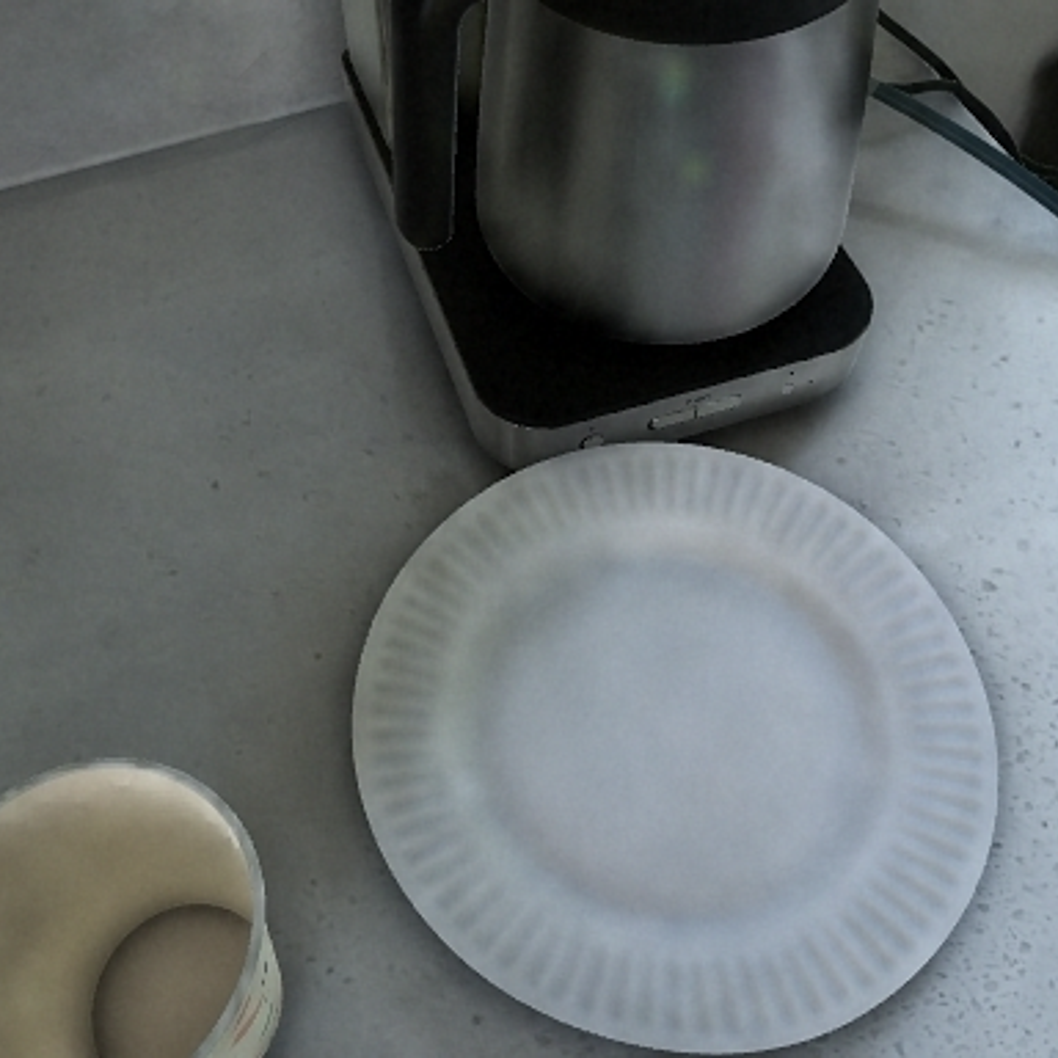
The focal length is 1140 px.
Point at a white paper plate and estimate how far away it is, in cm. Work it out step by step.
Location: (637, 629)
Endpoints: (446, 519), (907, 980)
Apparent size = √((907 - 446)² + (980 - 519)²) = 652 px
True size ≈ 22.7 cm
Distance = focal length × true size / apparent size = 1140 × 22.7 / 652 = 39.7 cm
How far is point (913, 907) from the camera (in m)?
0.371
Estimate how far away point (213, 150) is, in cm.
58.7
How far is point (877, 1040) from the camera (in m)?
0.362
